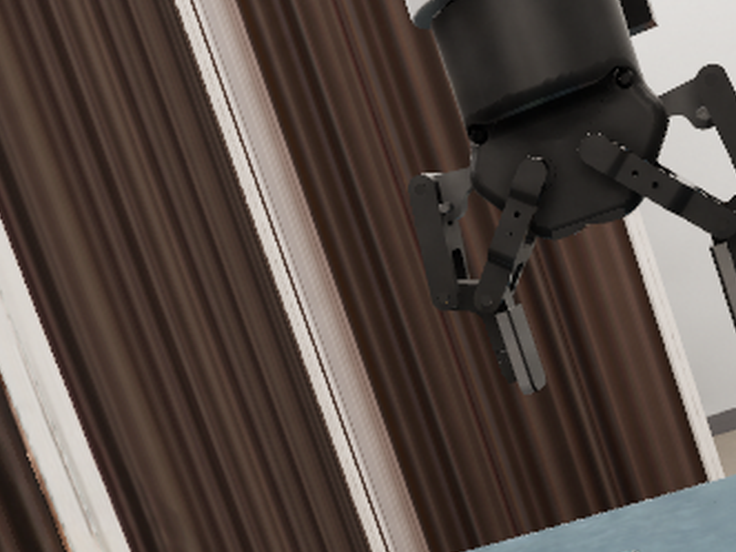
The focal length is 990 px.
Operator: Ranking the point at (550, 244) and the point at (198, 406) by distance from the camera, which comes out farther?
(A) the point at (550, 244)
(B) the point at (198, 406)
Robot: A
Operator: what depth is the point at (198, 393) at
(A) 1.182 m
(B) 0.793 m
(C) 0.532 m
(D) 0.357 m
Robot: A
Operator: Does the point at (189, 417) lie beyond 0.6 m of the camera?
(A) Yes
(B) No
Robot: A
